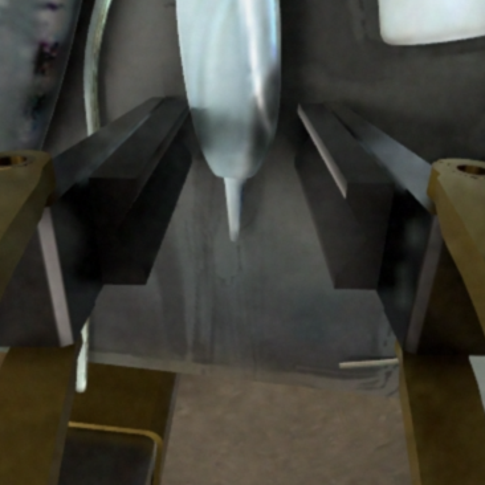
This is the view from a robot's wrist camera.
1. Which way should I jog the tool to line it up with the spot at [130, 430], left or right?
Left, no doubt.
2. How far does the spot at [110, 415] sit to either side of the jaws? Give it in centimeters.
It's 14.1 centimeters to the left.
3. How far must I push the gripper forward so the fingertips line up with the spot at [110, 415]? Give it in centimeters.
About 18.2 centimeters.
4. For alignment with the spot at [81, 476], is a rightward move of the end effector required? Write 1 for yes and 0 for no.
0
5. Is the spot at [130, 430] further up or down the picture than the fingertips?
The spot at [130, 430] is further down in the picture.
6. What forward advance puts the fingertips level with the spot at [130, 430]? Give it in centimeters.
The spot at [130, 430] is 17.0 centimeters ahead.
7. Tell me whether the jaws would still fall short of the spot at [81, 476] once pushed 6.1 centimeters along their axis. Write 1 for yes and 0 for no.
1
